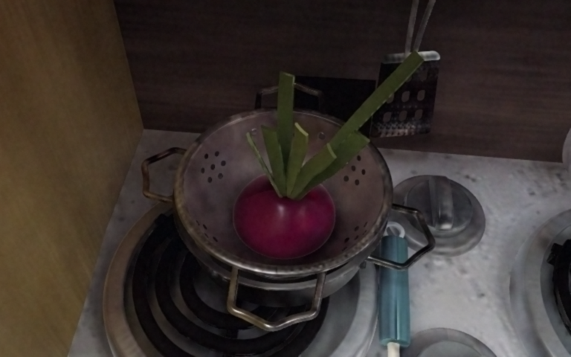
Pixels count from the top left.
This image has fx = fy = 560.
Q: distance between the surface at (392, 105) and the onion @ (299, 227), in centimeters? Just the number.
7.0

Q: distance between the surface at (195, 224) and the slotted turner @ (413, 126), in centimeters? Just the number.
11.1

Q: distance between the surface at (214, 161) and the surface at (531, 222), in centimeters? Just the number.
17.9

